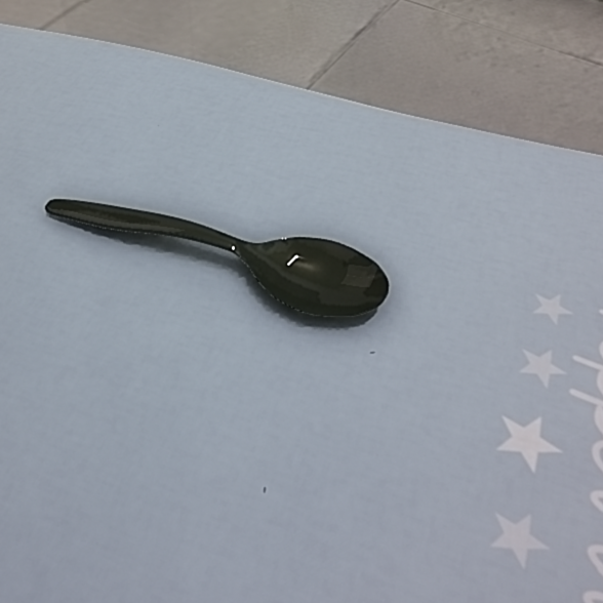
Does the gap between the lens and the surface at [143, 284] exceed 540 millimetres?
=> Nope.
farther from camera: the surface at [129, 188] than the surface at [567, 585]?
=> Yep.
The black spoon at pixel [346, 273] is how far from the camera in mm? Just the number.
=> 263
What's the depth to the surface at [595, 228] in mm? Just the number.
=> 287
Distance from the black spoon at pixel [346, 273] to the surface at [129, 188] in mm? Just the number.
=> 100
